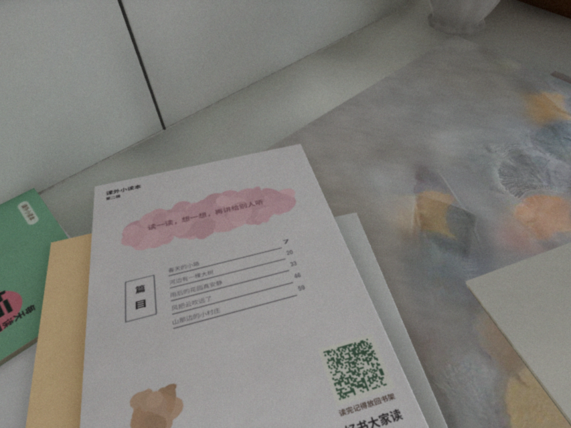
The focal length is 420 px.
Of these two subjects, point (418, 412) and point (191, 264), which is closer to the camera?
point (418, 412)

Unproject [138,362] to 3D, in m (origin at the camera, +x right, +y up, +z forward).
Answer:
(-0.082, -0.084, 0.240)

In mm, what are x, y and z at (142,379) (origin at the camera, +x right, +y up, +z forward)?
(-78, -91, 233)

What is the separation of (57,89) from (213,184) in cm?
13.6

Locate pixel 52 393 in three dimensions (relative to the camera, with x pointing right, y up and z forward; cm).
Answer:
(-12.8, -9.9, 23.6)

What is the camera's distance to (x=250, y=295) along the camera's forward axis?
0.263m

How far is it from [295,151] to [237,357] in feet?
0.591

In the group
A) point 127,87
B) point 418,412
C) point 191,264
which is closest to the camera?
point 418,412

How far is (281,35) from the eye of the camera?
0.438m

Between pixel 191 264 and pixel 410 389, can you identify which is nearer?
pixel 410 389

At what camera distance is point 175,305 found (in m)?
0.262

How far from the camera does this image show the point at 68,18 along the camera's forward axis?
0.301m

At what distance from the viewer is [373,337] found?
239mm

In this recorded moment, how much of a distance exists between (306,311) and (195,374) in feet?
0.234

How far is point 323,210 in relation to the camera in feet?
1.007

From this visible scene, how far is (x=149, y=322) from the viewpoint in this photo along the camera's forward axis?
0.256 m

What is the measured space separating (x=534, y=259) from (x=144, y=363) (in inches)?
9.05

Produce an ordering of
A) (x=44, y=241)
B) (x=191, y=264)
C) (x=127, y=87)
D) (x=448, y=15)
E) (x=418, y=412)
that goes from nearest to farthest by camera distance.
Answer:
(x=418, y=412), (x=191, y=264), (x=44, y=241), (x=127, y=87), (x=448, y=15)

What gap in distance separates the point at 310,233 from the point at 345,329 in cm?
7.6

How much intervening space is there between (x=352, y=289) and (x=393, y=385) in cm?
6.1

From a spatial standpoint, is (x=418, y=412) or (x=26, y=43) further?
(x=26, y=43)

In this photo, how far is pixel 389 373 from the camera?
22.5 centimetres

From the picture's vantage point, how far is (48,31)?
0.298m
